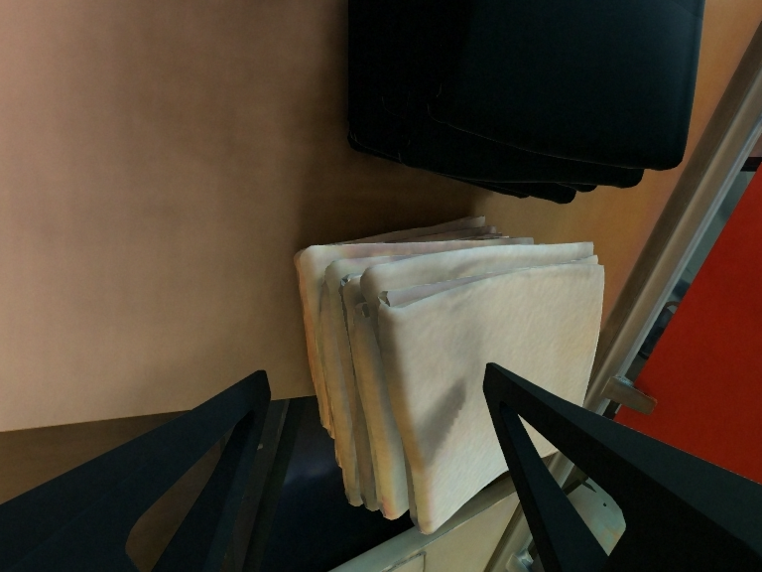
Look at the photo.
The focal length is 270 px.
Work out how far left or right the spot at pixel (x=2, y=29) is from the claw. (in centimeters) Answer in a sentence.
Taken left-right from the claw, the spot at pixel (x=2, y=29) is located 14.0 cm left.
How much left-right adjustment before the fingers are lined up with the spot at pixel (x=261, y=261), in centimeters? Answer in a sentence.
The TCP must translate sideways to align with the spot at pixel (x=261, y=261), by 7.5 cm left.
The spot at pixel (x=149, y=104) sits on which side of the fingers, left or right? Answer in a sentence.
Relative to the gripper, the spot at pixel (x=149, y=104) is on the left.
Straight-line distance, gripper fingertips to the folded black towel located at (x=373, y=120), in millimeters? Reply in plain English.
Straight-line range from the fingertips to the folded black towel located at (x=373, y=120): 125 mm.
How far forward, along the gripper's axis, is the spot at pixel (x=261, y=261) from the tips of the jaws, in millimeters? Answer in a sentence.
In the pointing direction, the distance still to close between the jaws and the spot at pixel (x=261, y=261) is 85 mm.
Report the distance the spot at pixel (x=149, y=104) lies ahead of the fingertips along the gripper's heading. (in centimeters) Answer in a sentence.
Looking down the gripper's axis, the fingertips are behind the spot at pixel (x=149, y=104) by 6.8 cm.
